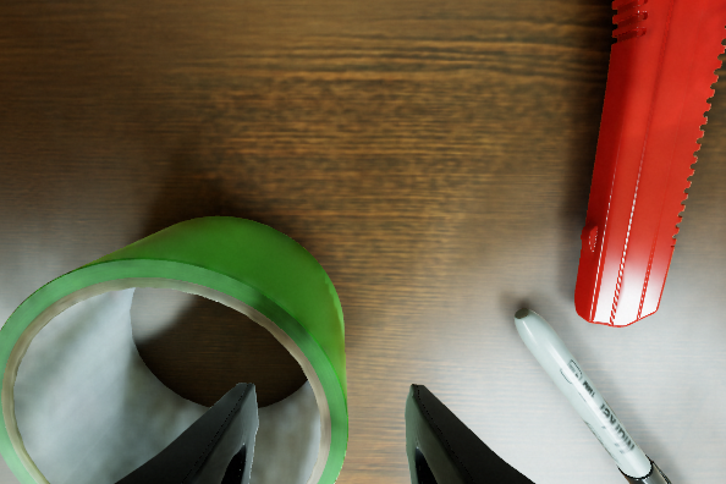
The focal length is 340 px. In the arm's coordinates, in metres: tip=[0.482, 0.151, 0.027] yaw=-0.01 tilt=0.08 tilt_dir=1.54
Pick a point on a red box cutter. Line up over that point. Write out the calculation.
Red box cutter: pixel (649, 76)
Where the gripper would land: (333, 330)
Offset right in the image ≈ 0.090 m
Offset up in the image ≈ 0.088 m
Image right, in the arm's axes = (cos(yaw), sin(yaw)) = (cos(-0.01), sin(-0.01)) = (1.000, -0.010)
Image up, in the arm's axes = (-sin(yaw), cos(yaw)) = (0.010, 1.000)
Move = offset right · image right + offset up · image up = 0.090 · (1.000, -0.010) + 0.088 · (0.010, 1.000) = (0.091, 0.087) m
Goal = tip + move = (0.482, 0.151) + (0.091, 0.087) = (0.573, 0.238) m
Length of the move = √(0.091² + 0.087²) = 0.126 m
Lined up to begin with (within 0.02 m)? 0.126 ≥ 0.02, so no
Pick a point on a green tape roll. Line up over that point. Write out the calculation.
Green tape roll: pixel (92, 405)
Where the gripper would land: (333, 330)
Offset right in the image ≈ -0.076 m
Offset up in the image ≈ -0.011 m
Image right, in the arm's axes = (cos(yaw), sin(yaw)) = (cos(-0.01), sin(-0.01)) = (1.000, -0.010)
Image up, in the arm's axes = (-sin(yaw), cos(yaw)) = (0.010, 1.000)
Move = offset right · image right + offset up · image up = -0.076 · (1.000, -0.010) + (-0.011) · (0.010, 1.000) = (-0.076, -0.010) m
Goal = tip + move = (0.482, 0.151) + (-0.076, -0.010) = (0.406, 0.141) m
Length of the move = √((-0.076)² + (-0.010)²) = 0.077 m
Lined up to begin with (within 0.02 m)? 0.077 ≥ 0.02, so no
